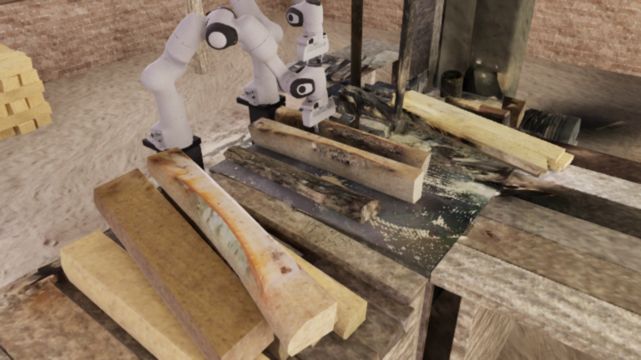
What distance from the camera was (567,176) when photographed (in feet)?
6.578

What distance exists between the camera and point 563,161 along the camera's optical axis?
2027 mm

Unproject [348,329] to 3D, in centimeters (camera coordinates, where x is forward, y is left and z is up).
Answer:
(141.6, -8.0, -42.8)

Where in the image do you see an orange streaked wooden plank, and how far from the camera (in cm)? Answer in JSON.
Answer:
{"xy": [300, 306], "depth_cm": 113.7}

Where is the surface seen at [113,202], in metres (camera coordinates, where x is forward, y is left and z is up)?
(1.529, 0.639, -0.071)

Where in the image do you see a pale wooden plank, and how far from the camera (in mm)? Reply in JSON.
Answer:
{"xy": [379, 167], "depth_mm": 1864}

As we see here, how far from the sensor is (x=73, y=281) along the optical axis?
4.995 feet

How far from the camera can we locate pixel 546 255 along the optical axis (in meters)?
1.599

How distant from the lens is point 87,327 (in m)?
1.443

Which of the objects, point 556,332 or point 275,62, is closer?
point 556,332

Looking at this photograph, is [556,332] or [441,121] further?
[441,121]

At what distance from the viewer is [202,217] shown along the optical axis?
1411 mm

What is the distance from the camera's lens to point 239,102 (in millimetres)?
2662

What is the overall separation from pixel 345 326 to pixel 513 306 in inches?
19.01

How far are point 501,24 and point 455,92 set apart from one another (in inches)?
17.77

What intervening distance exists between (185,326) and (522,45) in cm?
235.9

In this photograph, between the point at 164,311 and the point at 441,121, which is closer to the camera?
the point at 164,311

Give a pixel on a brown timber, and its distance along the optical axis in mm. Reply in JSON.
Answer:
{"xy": [198, 271], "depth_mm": 1330}

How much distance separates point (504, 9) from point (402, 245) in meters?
1.578

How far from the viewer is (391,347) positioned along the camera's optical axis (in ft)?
4.844

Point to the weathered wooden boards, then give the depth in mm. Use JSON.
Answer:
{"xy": [404, 289], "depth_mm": 1523}

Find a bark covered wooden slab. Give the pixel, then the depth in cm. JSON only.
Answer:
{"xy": [274, 169], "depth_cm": 197.6}
